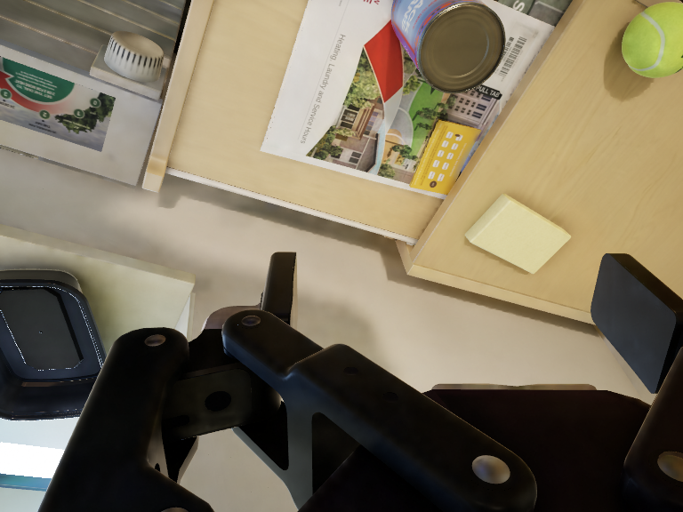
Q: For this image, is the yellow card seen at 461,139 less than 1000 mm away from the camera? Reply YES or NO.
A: YES
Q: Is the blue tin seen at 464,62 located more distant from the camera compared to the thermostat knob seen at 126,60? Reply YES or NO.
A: NO
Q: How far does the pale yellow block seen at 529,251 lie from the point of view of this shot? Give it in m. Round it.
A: 0.69 m or so.
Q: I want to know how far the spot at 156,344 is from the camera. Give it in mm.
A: Somewhere near 105 mm.
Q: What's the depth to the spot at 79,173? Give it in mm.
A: Close to 691 mm.
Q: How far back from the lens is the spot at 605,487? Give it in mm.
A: Looks like 76 mm.
